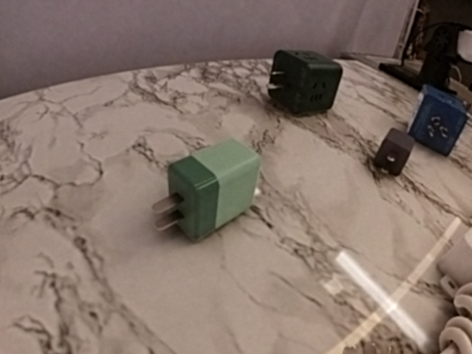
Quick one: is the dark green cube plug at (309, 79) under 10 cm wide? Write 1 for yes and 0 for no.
1
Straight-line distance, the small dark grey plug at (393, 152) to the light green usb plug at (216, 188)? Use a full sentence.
From the small dark grey plug at (393, 152) to the light green usb plug at (216, 188) it is 16.4 cm.
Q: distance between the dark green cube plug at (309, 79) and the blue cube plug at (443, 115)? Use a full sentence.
distance from the dark green cube plug at (309, 79) to the blue cube plug at (443, 115) is roughly 16.3 cm
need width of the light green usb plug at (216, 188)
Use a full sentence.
Edge to edge, the light green usb plug at (216, 188) spans 5.8 cm.
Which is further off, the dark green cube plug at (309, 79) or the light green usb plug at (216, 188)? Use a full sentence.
Out of the dark green cube plug at (309, 79) and the light green usb plug at (216, 188), the one further from the camera is the dark green cube plug.
